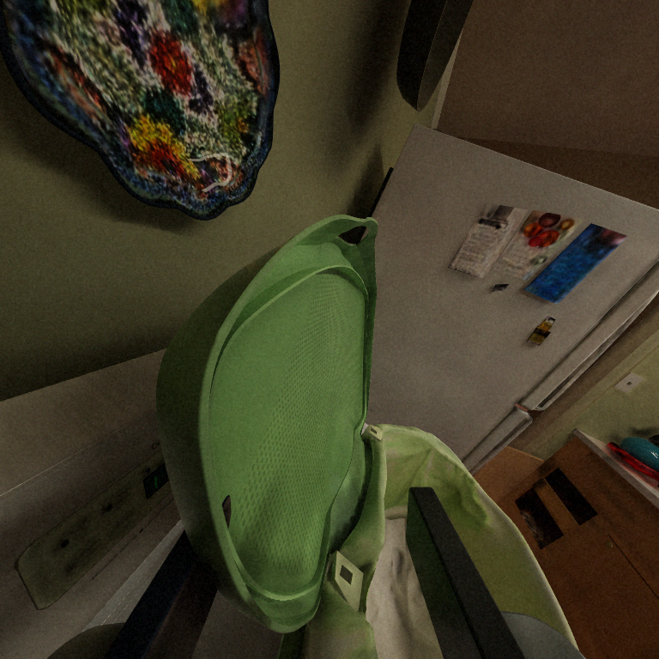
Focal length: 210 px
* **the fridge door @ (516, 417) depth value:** 68.6 cm.
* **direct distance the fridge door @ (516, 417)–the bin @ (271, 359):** 91.2 cm.
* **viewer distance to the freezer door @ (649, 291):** 52.6 cm.
